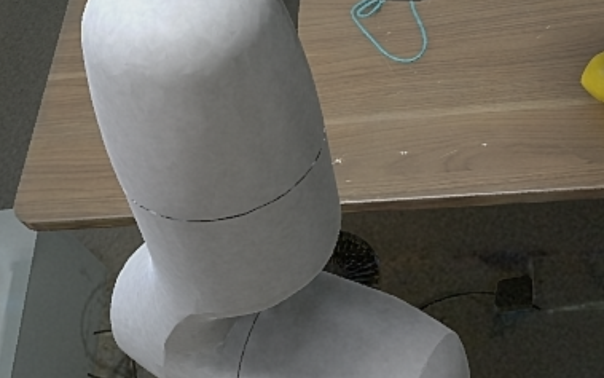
<question>Depth reading at the toy lemon at (603, 77), in centimeters? Roughly is fine. Spell it out.</question>
<answer>One hundred two centimetres</answer>
<question>camera to pixel (472, 254) distance pls
Use centimeters. Roughly is fine. Spell it out.</question>
<answer>One hundred ninety-six centimetres</answer>
<question>What's the z-distance of pixel (137, 166) from the camera, in centimeters? Roughly is fine. Spell it out.</question>
<answer>Forty-five centimetres</answer>
<question>Where along the depth axis is pixel (80, 165), counting from the camera, in centimeters? Roughly is fine. Spell it out.</question>
<answer>One hundred twenty-two centimetres</answer>
<question>I need to know: is pixel (488, 362) nearer the camera than pixel (196, 168) is?</question>
<answer>No</answer>
